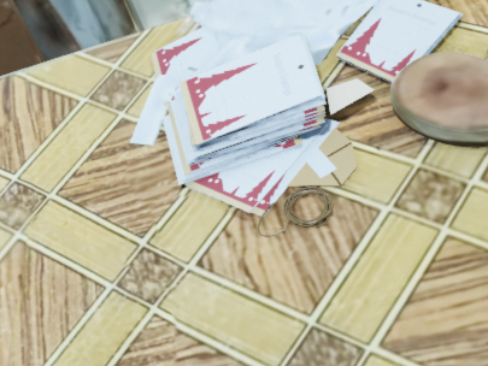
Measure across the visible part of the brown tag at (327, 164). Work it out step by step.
True span ~ 4.7 cm
Opposite edges: (301, 186), (352, 144)
Span in pixels = sqrt((352 - 301)**2 + (186 - 144)**2) = 66 px
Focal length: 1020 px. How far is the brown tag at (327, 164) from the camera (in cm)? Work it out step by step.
Depth = focal length * true span / span in pixels = 1020 * 4.7 / 66 = 72.6 cm
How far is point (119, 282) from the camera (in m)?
0.679
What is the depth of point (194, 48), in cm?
80.4
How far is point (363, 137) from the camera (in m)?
0.699
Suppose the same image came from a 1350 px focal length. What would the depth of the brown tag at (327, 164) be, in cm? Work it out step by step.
Depth = focal length * true span / span in pixels = 1350 * 4.7 / 66 = 96.1 cm
